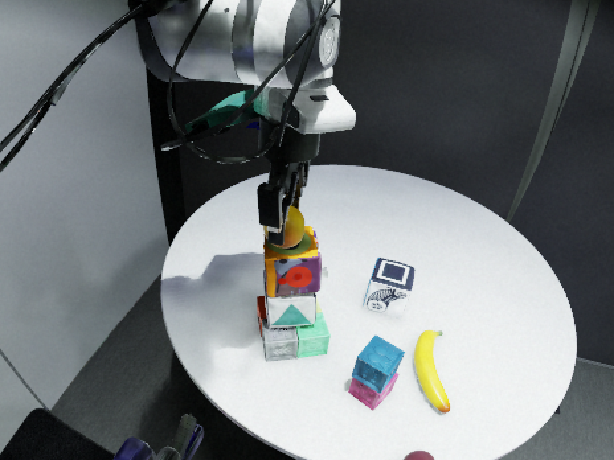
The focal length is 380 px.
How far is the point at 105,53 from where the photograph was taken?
108.9cm

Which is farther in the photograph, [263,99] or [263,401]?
[263,401]

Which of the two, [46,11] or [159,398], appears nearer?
[46,11]

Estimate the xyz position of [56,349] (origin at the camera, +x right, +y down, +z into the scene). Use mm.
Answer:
(-930, 417, 1149)

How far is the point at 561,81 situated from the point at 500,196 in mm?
486

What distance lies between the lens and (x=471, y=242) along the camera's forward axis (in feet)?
3.174

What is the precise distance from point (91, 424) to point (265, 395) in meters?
1.018

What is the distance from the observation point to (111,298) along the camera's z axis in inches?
57.13

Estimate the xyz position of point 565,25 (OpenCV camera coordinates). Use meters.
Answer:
(0.800, -0.669, 0.895)

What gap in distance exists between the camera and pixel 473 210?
1110mm

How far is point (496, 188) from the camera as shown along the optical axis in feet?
4.203

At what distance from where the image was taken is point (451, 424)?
53.5 cm

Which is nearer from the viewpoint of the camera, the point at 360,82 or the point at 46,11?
the point at 46,11

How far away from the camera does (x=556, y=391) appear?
0.584 m

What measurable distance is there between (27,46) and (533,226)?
5.811 feet

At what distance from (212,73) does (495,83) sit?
1.105 meters

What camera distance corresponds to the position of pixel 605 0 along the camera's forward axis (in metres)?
0.774
